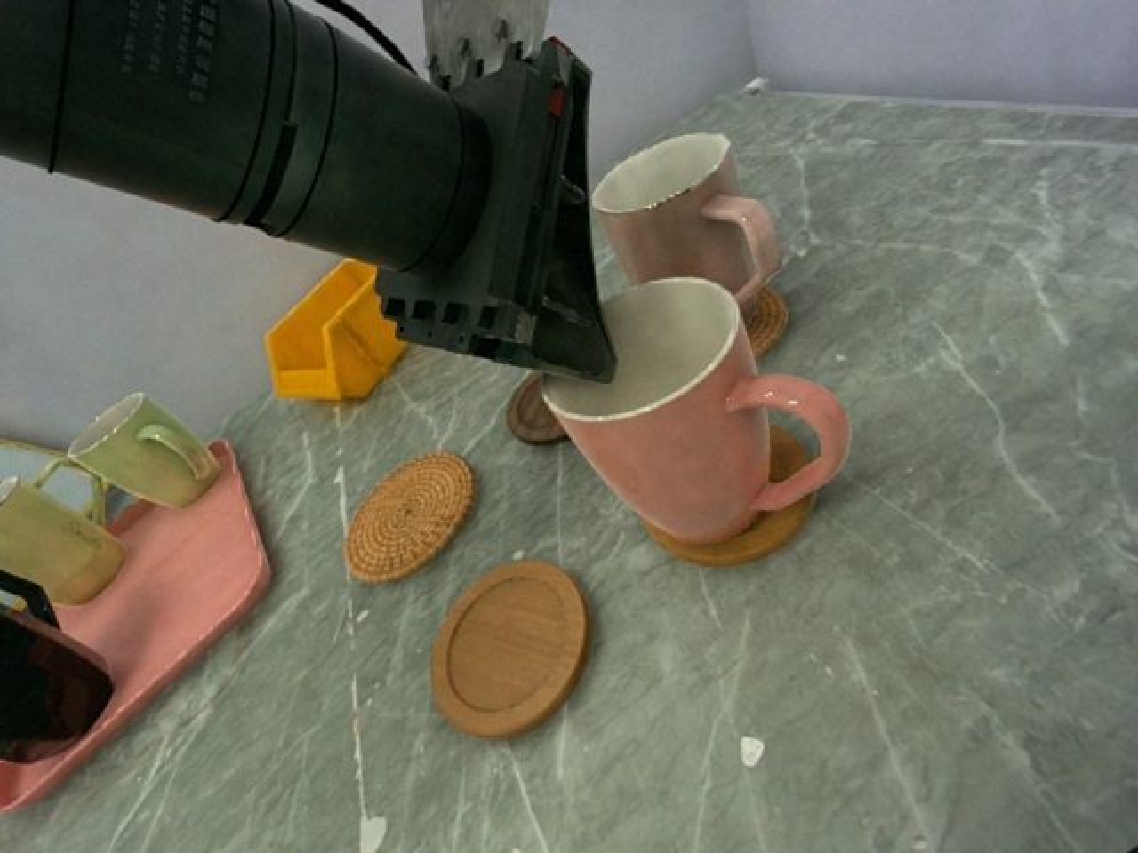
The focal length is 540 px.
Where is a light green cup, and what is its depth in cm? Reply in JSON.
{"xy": [160, 446], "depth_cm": 51.7}
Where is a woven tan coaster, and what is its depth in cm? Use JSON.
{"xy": [425, 491], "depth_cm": 39.6}
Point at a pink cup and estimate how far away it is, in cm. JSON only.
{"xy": [657, 452], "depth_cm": 19.8}
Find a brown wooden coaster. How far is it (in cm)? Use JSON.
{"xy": [489, 690], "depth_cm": 26.5}
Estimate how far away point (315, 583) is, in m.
0.389
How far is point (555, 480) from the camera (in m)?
0.354
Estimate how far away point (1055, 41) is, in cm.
41.8
